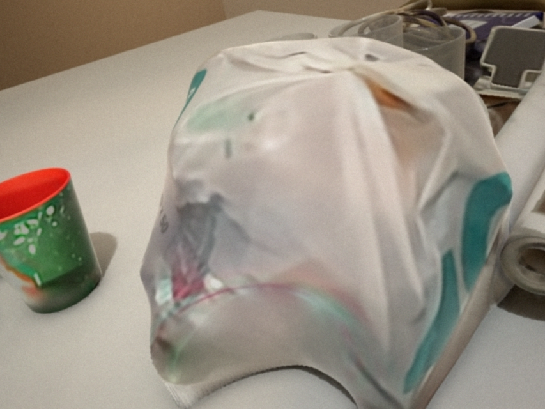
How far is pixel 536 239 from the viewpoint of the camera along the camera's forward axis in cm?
24.7

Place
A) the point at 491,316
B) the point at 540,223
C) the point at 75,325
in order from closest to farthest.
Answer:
1. the point at 540,223
2. the point at 491,316
3. the point at 75,325

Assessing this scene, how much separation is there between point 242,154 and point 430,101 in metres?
0.088

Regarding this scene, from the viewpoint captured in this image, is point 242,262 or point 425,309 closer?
point 425,309

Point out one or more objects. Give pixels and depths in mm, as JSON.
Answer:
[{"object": "green cup", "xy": [53, 241], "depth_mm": 373}]

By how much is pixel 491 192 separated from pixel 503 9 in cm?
92.9

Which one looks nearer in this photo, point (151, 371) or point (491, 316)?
point (491, 316)

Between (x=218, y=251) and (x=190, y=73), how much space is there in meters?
0.867

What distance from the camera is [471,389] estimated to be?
0.255 meters

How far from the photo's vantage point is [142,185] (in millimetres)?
587

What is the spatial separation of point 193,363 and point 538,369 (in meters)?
0.177

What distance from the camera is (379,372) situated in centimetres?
22.0

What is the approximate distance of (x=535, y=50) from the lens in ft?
1.764

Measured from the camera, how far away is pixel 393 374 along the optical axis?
0.221m

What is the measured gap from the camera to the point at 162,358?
256 millimetres

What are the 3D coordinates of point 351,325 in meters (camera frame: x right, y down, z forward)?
(0.033, 0.052, 0.215)

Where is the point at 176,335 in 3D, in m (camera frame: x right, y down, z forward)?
(-0.049, 0.068, 0.260)

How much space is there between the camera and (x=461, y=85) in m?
0.236
